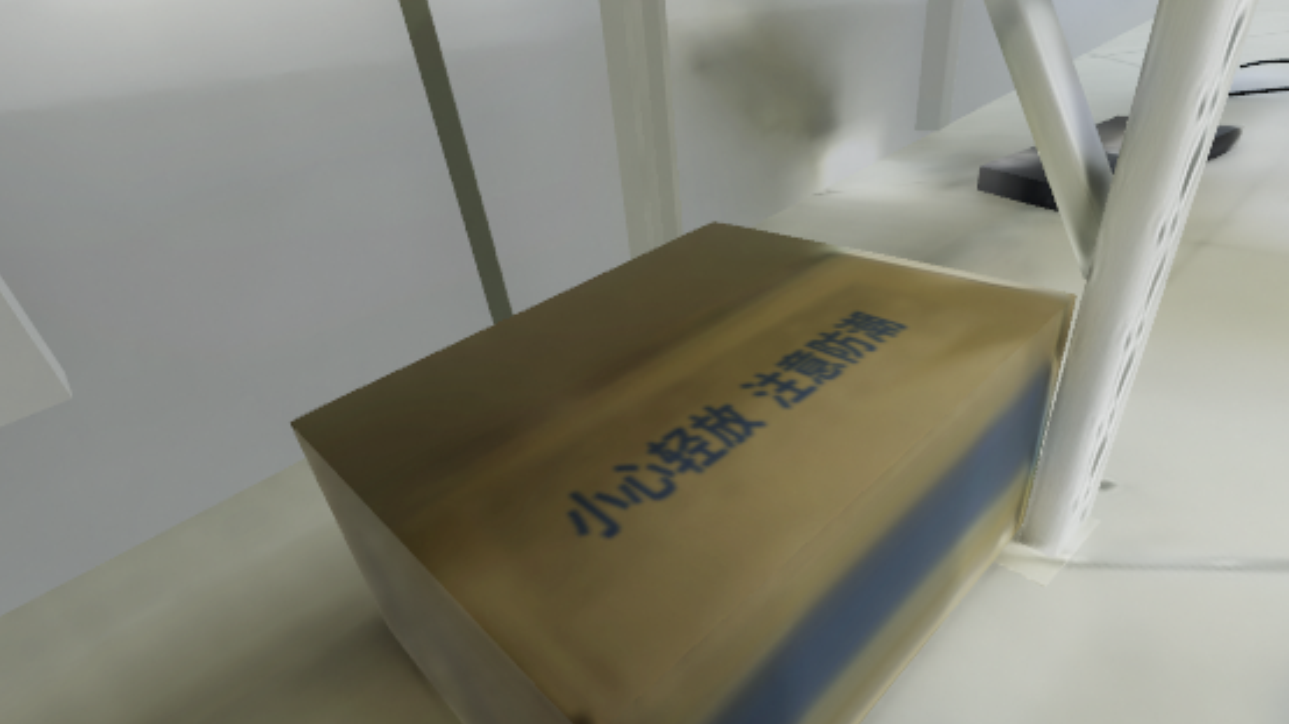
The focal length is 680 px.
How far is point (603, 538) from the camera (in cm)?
26.9
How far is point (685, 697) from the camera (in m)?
0.23
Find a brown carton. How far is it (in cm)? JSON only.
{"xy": [696, 508], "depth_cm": 27.6}
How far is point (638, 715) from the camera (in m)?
0.21
